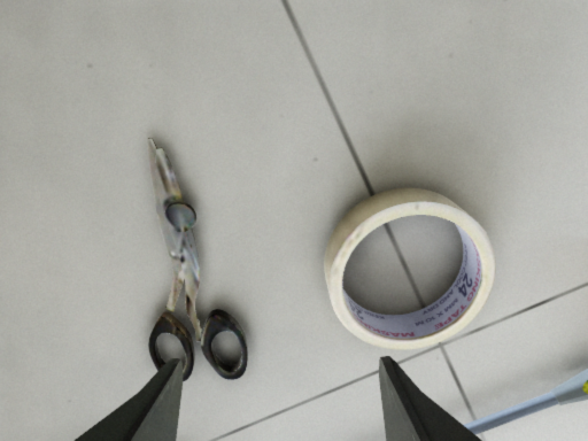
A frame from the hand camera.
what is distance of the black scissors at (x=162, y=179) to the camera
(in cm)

22.0 cm

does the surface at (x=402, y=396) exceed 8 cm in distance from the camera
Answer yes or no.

yes

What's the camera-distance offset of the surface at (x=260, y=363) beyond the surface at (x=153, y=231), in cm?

3.6 cm

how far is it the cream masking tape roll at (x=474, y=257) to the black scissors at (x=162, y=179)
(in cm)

17.7 cm

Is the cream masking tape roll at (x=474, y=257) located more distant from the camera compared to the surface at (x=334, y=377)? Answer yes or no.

no

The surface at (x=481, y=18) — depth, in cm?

20.2 cm

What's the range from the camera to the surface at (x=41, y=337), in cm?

25.8 cm

